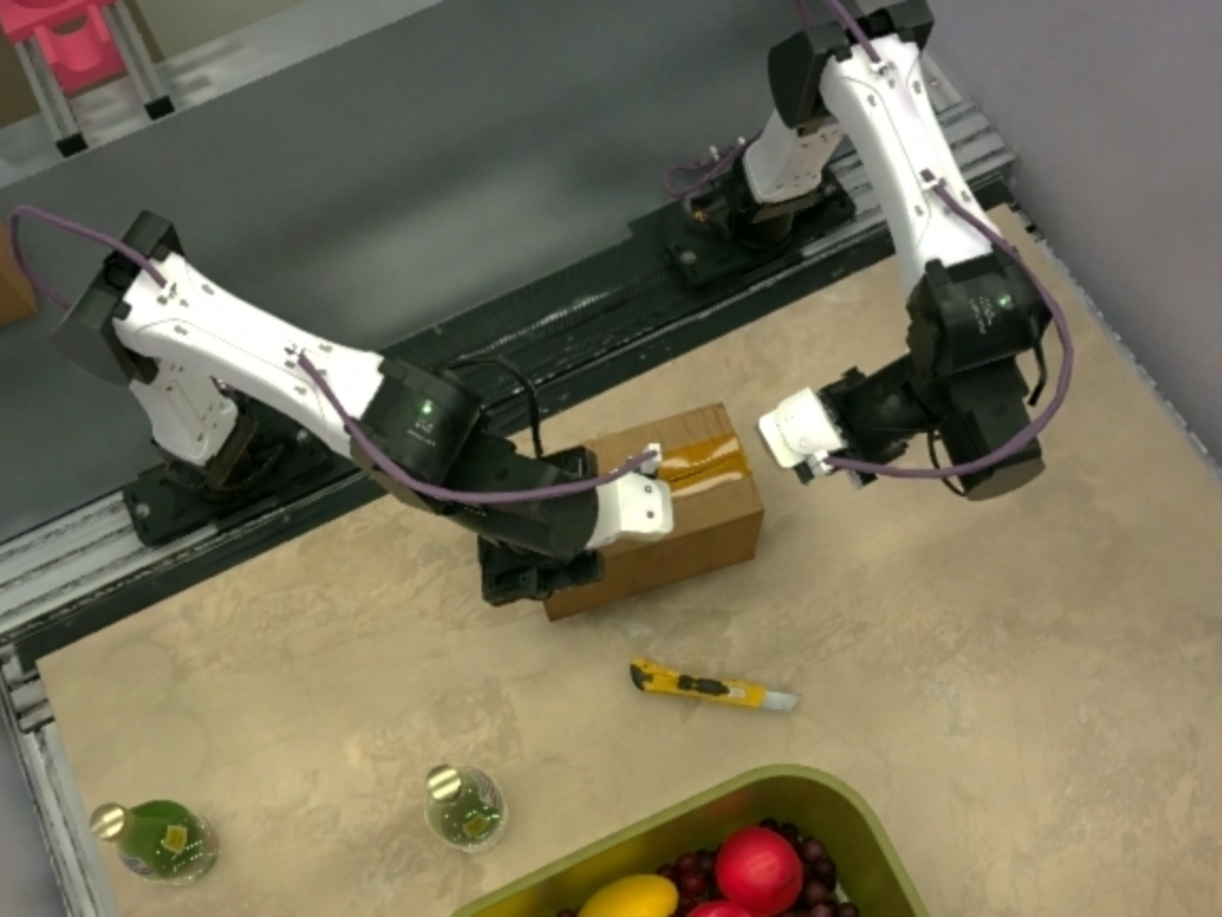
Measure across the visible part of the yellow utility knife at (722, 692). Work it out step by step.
True size ≈ 15.1 cm
Endpoints: (630, 672), (791, 708)
Size in the image = √((791 − 630)² + (708 − 672)²) = 165 px
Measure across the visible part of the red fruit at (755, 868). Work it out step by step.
True size ≈ 7.2 cm
Endpoints: (719, 850), (799, 890)
Size in the image = √((799 − 719)² + (890 − 850)²) = 89 px
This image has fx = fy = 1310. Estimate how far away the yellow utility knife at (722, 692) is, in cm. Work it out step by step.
Depth = focal length × true size ÷ size in the image = 1310 × 15.1 ÷ 165 = 119.9 cm
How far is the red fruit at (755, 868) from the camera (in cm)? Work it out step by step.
Depth = focal length × true size ÷ size in the image = 1310 × 7.2 ÷ 89 = 106.0 cm
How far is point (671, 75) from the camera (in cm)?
149.8
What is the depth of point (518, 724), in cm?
122.4
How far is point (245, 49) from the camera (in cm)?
154.8
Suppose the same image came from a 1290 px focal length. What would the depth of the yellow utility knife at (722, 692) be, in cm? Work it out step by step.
Depth = focal length × true size ÷ size in the image = 1290 × 15.1 ÷ 165 = 118.1 cm
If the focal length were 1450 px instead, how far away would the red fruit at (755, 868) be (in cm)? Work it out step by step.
Depth = focal length × true size ÷ size in the image = 1450 × 7.2 ÷ 89 = 117.3 cm
